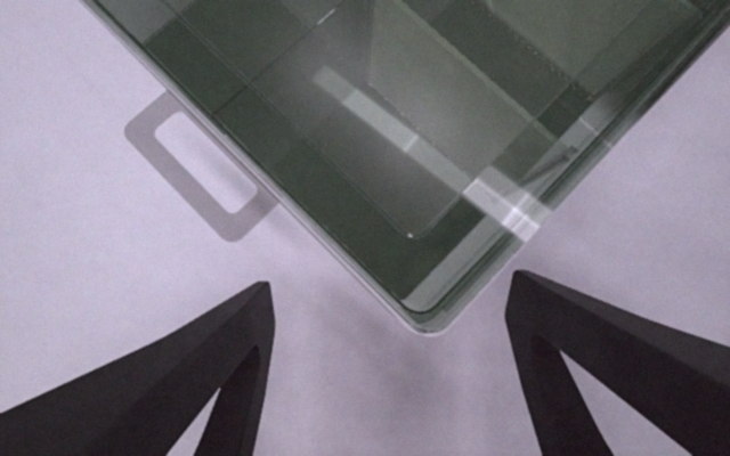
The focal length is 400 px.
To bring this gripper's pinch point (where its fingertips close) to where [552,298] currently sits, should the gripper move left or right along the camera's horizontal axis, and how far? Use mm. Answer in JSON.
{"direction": "right", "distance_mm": 28}

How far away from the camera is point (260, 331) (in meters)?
0.08

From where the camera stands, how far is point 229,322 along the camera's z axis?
66 millimetres

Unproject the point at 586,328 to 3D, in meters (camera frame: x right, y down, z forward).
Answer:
(0.034, 0.016, 0.062)

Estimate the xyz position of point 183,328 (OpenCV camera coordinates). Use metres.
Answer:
(-0.028, 0.016, 0.062)

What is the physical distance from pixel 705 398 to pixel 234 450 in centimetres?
7.0

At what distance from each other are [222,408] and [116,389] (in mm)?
36

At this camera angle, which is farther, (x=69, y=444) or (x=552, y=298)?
(x=552, y=298)

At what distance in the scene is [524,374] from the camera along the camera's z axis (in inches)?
3.33

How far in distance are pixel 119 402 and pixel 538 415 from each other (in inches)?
2.85

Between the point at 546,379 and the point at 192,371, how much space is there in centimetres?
6.4

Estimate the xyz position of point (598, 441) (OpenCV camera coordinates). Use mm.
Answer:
(41, 38, 70)

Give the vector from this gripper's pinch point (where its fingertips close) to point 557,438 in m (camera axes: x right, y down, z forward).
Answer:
(0.029, 0.021, -0.023)

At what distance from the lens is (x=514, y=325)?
0.09 m

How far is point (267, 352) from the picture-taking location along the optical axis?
0.293ft

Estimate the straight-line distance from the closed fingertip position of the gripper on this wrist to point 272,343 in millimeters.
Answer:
30

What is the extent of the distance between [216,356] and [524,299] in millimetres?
61

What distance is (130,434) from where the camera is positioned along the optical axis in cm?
4.1

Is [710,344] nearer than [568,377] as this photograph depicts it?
Yes

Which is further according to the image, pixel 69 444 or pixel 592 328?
pixel 592 328

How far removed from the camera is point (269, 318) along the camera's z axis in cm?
9.2

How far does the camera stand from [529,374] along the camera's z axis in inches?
3.22

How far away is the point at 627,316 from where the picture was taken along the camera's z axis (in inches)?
2.33

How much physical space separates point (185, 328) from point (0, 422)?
25 mm
